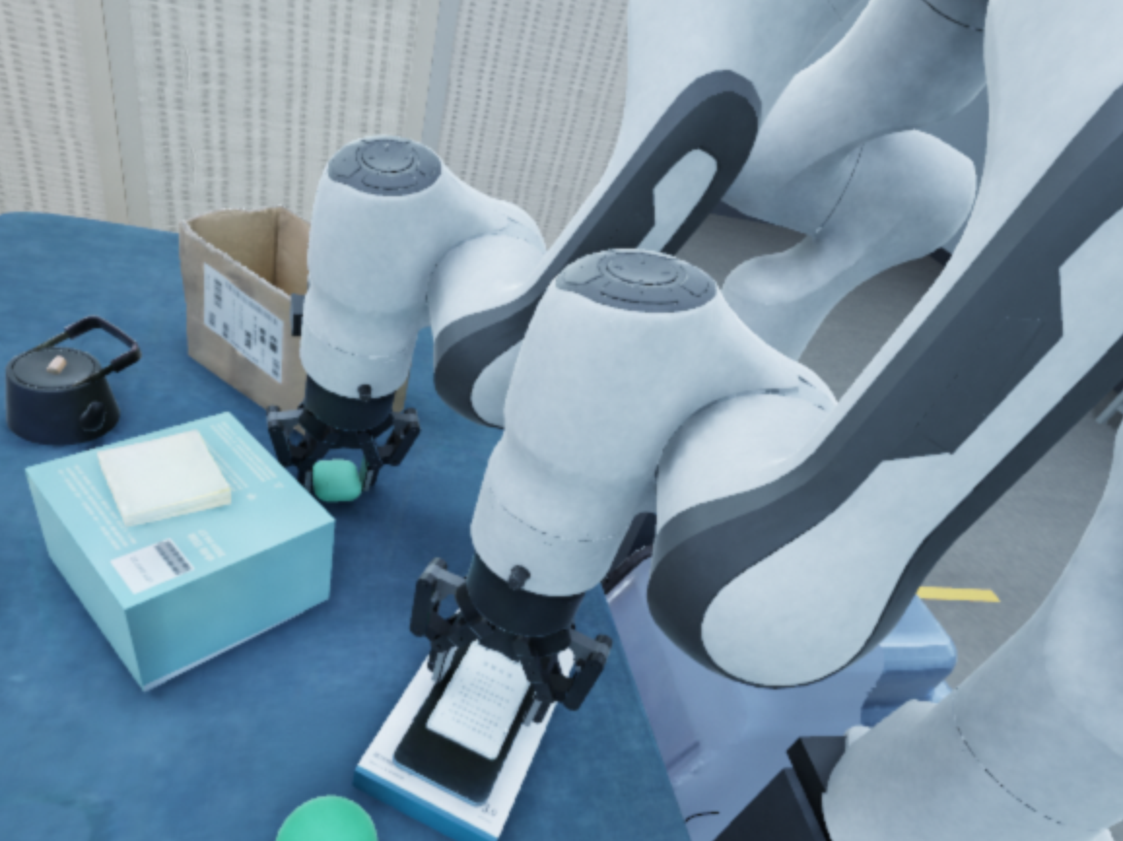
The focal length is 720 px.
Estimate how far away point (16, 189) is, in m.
1.277
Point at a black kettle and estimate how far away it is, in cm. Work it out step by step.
Pixel: (78, 418)
Edges: (8, 425), (139, 350)
Apparent span = sqrt((139 - 8)**2 + (425 - 350)**2) = 151 px
True span ~ 13.8 cm
Depth = focal length * true span / apparent span = 720 * 13.8 / 151 = 65.8 cm
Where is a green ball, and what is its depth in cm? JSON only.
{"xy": [335, 834], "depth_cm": 42.2}
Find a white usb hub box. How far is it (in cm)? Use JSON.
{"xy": [389, 791], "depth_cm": 49.3}
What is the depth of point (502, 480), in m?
0.380
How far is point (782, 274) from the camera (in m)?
0.736
